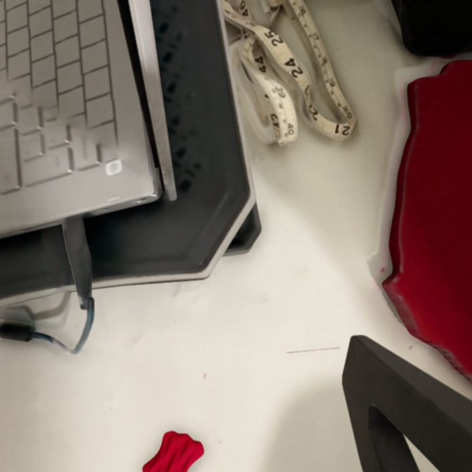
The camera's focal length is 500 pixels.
To aim straight at the spot at pixel (162, 460), how far up or down in the gripper's own frame should the gripper travel?
a. 19.7 cm down
b. 19.7 cm up
a
Tell me whether the cream measuring tape at (281, 104) sits left of the fingers.
a. No
b. Yes
a
tcp to the cream measuring tape at (281, 104) along the approach axis, how far
a. 96.0 cm
b. 61.7 cm
c. 39.6 cm
d. 25.5 cm
d
Is the target, the dark laptop cable at (0, 330), left or right of where the fingers are?
a. right
b. left
b
How much reach is still needed along the approach axis to get level with the dark laptop cable at (0, 330)?
a. 18.6 cm
b. 9.1 cm
a
what's the forward distance to the spot at pixel (162, 460) from the fingertips along the tool axis
a. 12.1 cm
b. 5.6 cm
a
